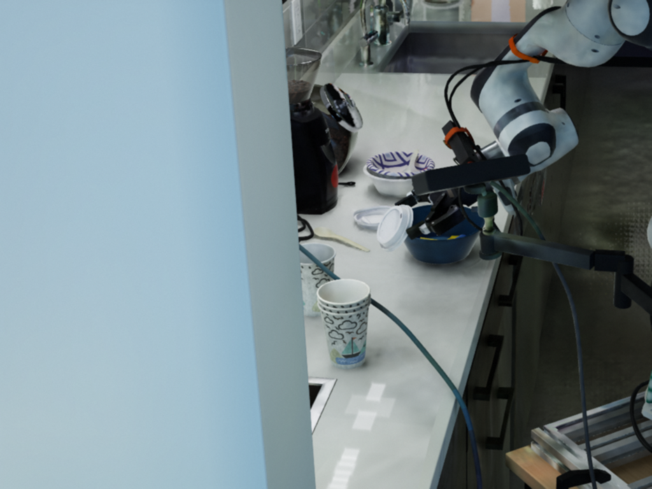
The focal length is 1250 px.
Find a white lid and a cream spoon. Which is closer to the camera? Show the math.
White lid: at (395, 219), depth: about 226.2 cm
Cream spoon: at (320, 232), depth: about 258.9 cm
Depths: 226.2 < 258.9
Closer: white lid
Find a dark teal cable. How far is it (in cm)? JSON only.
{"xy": [460, 400], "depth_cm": 198.4}
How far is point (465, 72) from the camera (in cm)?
410.6
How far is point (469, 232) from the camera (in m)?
2.496
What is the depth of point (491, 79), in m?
2.144
